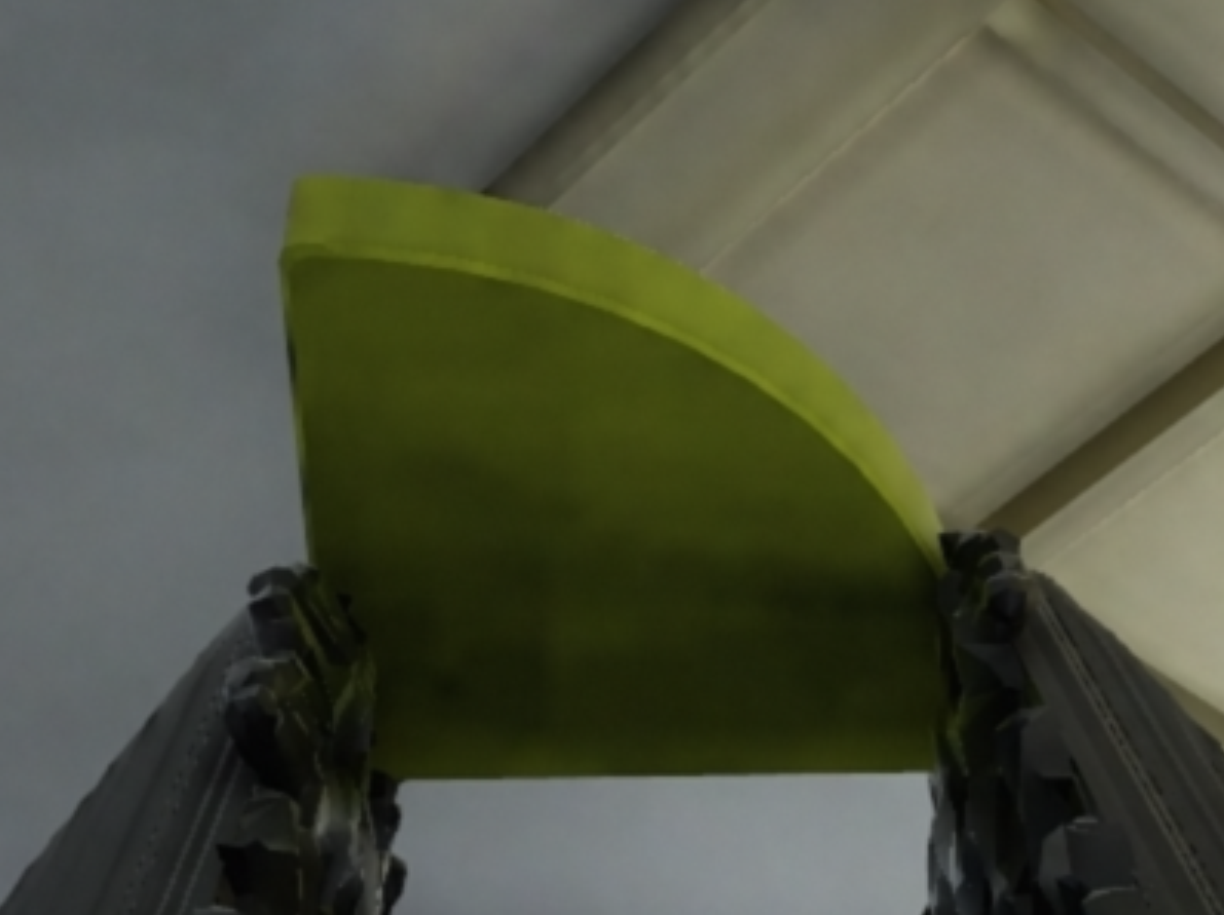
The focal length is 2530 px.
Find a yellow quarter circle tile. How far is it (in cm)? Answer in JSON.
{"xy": [522, 559], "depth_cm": 9.3}
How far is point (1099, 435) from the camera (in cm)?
14.4
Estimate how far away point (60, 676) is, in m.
0.158
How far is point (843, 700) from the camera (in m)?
0.098
